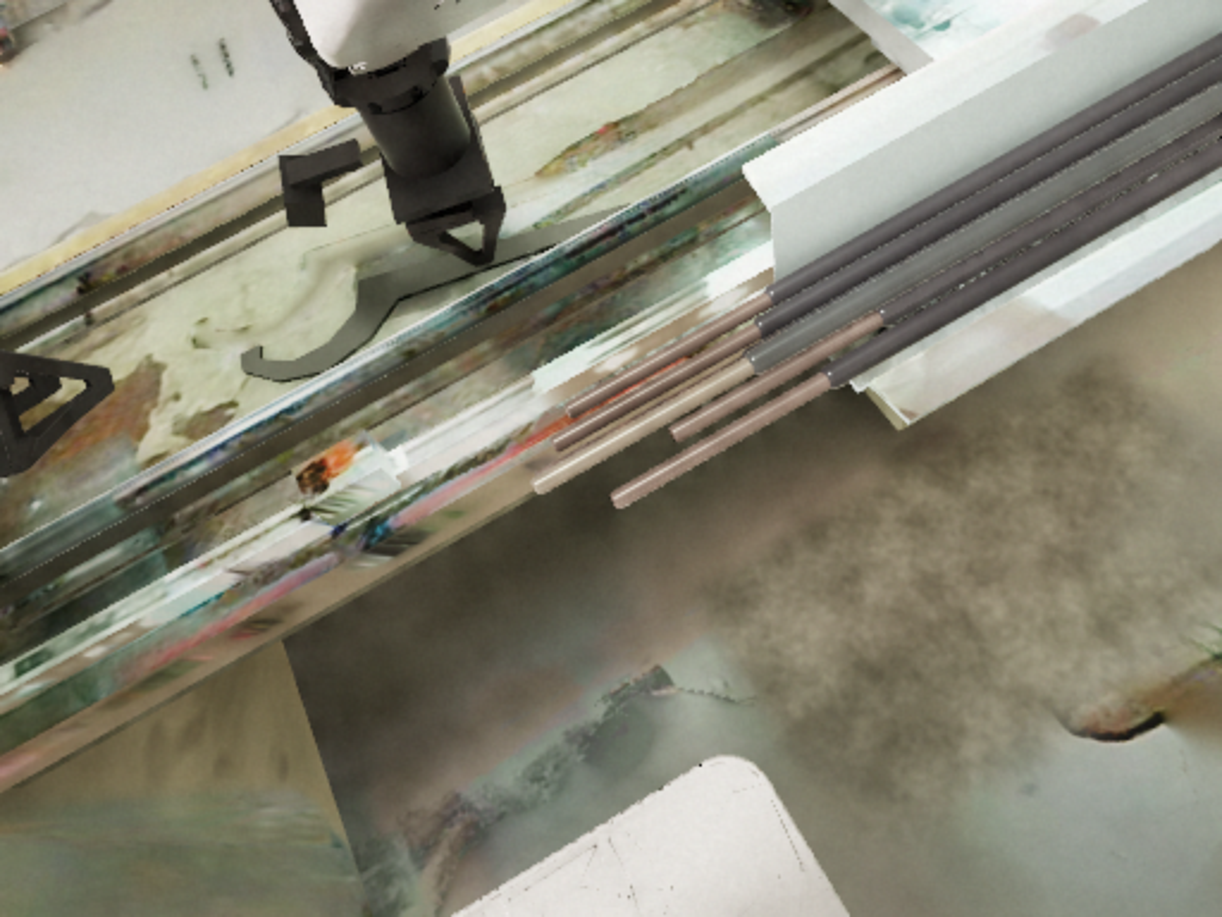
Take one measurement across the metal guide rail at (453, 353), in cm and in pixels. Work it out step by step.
True size ≈ 5.5 cm
Edge pixels: (432, 313), (467, 377)
Apparent size = √((467 - 432)² + (377 - 313)²) = 73 px
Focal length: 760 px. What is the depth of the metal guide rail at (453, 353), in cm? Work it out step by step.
Distance = focal length × true size / apparent size = 760 × 5.5 / 73 = 57.3 cm
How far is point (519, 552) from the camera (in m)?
1.24
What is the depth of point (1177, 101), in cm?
45.6
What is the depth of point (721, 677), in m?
1.11
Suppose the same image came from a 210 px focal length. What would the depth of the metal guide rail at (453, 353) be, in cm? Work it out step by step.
Distance = focal length × true size / apparent size = 210 × 5.5 / 73 = 15.8 cm
